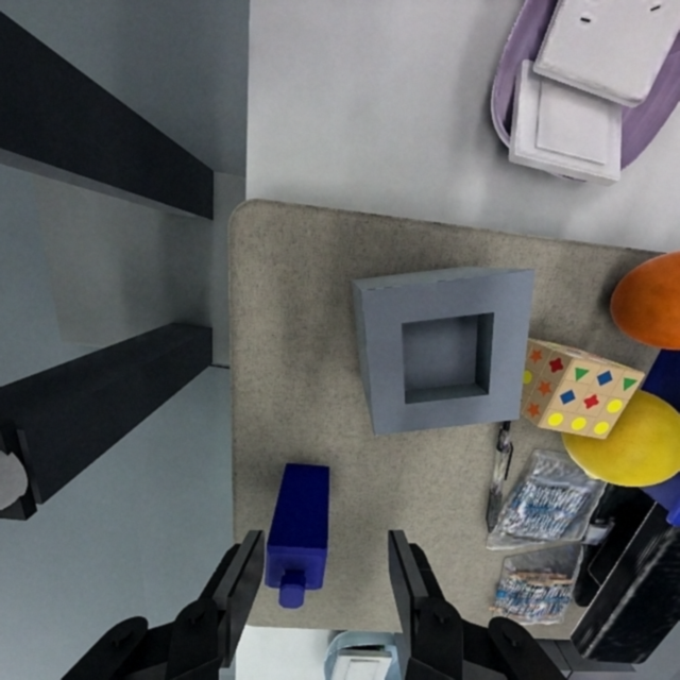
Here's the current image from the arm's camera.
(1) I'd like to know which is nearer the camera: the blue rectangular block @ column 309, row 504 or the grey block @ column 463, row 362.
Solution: The grey block.
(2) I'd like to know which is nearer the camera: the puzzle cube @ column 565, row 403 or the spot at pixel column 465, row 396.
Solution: The spot at pixel column 465, row 396.
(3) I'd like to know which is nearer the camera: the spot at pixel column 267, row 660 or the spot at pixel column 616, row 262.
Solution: The spot at pixel column 616, row 262.
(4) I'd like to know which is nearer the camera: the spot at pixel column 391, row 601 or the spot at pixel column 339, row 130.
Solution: The spot at pixel column 339, row 130.
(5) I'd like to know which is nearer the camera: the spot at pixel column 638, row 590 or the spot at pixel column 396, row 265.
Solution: The spot at pixel column 396, row 265.
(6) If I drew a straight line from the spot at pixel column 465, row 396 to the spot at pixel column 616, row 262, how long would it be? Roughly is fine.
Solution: Roughly 0.18 meters.
